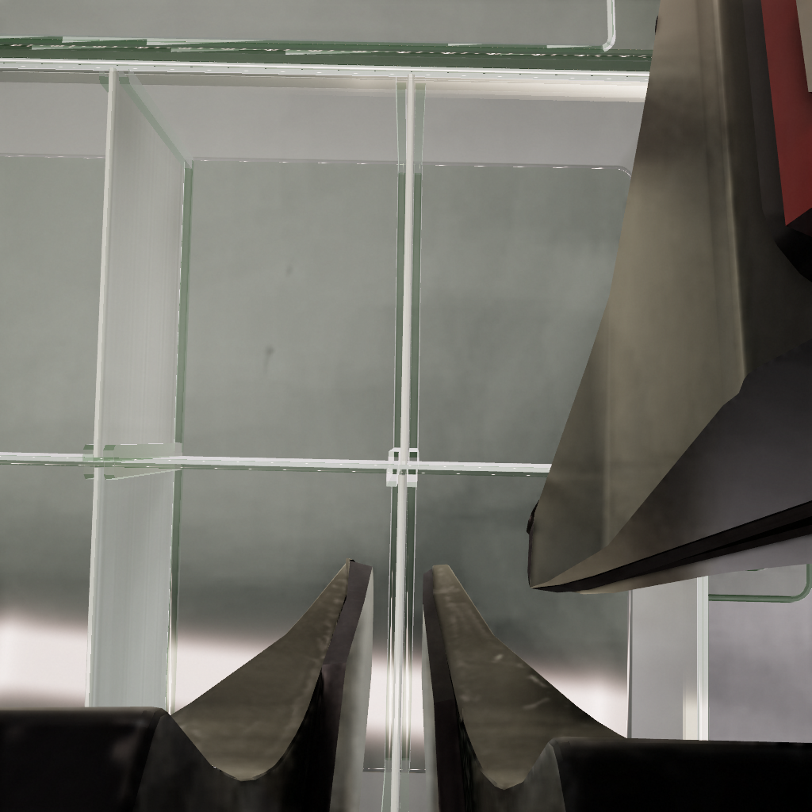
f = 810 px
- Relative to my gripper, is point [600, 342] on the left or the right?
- right
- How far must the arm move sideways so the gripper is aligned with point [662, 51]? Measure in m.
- right by 0.032 m
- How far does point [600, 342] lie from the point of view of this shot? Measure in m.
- about 0.115 m
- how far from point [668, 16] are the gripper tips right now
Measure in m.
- about 0.092 m
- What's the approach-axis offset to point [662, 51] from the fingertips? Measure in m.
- about 0.017 m
